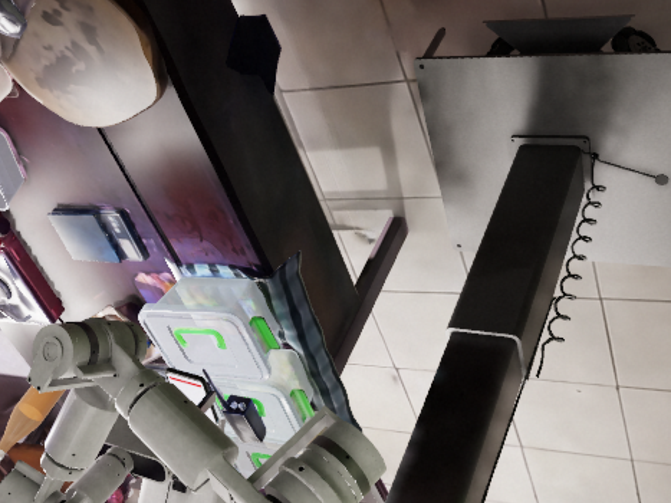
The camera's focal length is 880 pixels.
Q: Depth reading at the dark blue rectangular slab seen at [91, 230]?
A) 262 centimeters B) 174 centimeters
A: B
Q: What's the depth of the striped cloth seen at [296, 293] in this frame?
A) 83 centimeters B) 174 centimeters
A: B
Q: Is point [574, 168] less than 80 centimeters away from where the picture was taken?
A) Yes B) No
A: B
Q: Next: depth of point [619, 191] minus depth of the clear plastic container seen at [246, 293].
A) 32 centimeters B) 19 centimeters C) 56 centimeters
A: A
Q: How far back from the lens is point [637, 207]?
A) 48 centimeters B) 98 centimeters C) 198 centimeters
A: C
